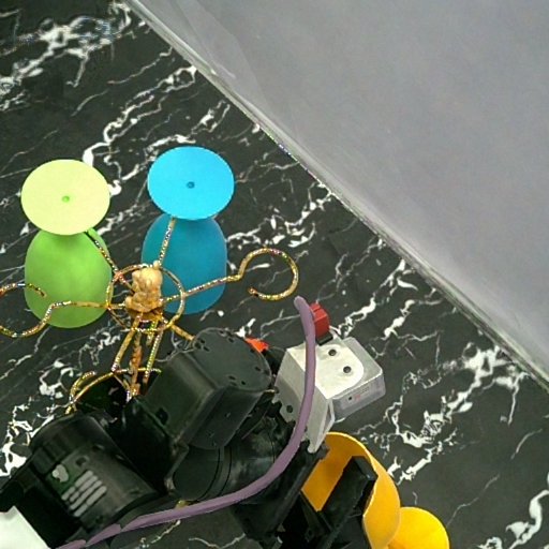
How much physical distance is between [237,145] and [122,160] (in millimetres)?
128

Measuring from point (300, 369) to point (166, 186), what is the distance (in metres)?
0.406

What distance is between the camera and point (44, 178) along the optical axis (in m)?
1.518

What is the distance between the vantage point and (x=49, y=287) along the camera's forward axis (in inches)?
62.33

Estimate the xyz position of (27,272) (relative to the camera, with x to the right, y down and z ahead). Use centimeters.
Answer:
(-22.6, -0.1, 160.0)

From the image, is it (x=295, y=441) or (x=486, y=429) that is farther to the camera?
(x=486, y=429)

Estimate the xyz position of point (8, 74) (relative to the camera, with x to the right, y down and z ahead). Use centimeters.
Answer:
(-29.7, -22.3, 195.0)

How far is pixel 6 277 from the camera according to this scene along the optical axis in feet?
5.969

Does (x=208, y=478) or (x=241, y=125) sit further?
(x=241, y=125)

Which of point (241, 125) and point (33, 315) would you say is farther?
point (241, 125)

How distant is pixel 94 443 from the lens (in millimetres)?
1082

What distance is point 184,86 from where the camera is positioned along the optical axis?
77.28 inches

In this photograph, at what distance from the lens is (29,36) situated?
1978 millimetres

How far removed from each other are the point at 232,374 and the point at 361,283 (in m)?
0.768

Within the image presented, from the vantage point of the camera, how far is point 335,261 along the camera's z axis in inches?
73.41

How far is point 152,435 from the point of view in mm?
1102

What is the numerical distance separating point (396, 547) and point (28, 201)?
0.435m

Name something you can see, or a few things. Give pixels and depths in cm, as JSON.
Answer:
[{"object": "gold wine glass rack", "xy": [139, 307], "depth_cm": 147.9}]
